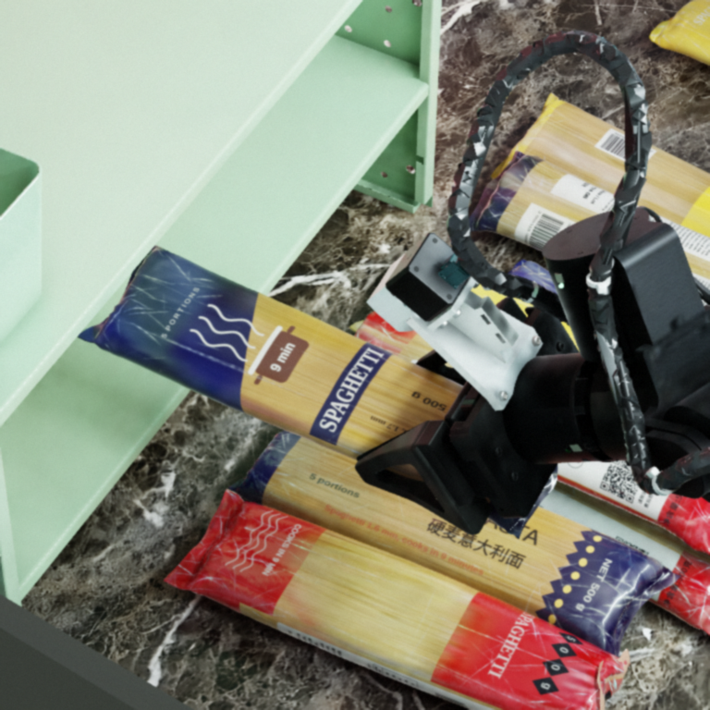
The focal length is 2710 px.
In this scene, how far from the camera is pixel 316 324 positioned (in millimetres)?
1522

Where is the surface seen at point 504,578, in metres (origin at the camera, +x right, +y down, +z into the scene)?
(0.090, 0.134, 1.628)

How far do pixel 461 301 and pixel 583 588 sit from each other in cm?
29.6

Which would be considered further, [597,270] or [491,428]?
[491,428]

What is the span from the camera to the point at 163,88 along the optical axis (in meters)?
1.561

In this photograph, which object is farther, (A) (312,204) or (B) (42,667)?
(A) (312,204)

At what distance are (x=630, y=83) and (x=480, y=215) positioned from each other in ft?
1.748

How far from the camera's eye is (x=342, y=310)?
1819mm

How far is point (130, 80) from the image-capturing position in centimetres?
156.5

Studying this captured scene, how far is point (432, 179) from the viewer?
1856 mm

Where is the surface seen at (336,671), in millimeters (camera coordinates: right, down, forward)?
(-11, 190, 1624)

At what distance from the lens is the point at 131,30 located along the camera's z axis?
159.4 centimetres

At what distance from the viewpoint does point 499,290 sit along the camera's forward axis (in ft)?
4.506

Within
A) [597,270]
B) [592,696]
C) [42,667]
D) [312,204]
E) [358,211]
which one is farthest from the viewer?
[358,211]

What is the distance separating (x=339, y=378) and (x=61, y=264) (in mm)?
165

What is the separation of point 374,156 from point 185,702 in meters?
0.377

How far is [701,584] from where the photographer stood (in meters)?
1.631
